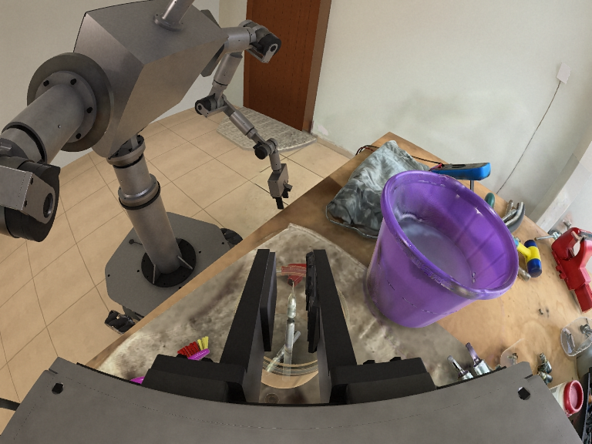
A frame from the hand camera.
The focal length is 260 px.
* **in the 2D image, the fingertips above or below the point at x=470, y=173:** Below
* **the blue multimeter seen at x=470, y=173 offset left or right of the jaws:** Right by 33.7cm
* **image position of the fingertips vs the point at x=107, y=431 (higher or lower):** Higher
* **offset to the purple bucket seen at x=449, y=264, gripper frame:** Right by 19.5cm / down by 7.6cm / forward by 12.4cm
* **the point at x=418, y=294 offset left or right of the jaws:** Right by 12.1cm
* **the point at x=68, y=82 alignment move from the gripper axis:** Left by 31.4cm / up by 17.7cm
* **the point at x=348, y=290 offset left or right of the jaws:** Right by 6.9cm
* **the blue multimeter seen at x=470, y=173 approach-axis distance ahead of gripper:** 29.7cm
